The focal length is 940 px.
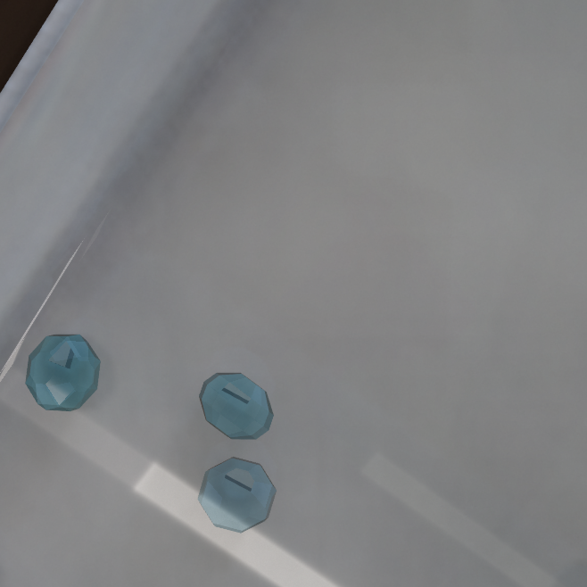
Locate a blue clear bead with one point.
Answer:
(231, 498)

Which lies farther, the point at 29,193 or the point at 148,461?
the point at 148,461

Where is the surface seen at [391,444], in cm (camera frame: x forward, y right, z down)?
(13.8, 1.4, 2.2)

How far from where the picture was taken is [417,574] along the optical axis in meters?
0.143

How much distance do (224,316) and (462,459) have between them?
1.62 inches

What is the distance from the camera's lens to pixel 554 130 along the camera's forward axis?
126 mm

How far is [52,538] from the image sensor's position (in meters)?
0.142

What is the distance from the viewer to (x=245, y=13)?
122 millimetres

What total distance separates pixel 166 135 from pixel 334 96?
0.90 inches

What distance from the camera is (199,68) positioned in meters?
0.124

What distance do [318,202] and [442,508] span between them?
0.050m

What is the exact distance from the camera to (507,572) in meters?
0.143

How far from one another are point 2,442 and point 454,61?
0.274ft

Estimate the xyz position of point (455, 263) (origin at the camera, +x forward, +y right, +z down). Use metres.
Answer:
(0.131, 0.022, -0.004)

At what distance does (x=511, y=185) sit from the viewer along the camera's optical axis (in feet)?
0.420

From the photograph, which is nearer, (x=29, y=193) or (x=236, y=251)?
(x=29, y=193)

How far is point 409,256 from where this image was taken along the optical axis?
13.1 cm
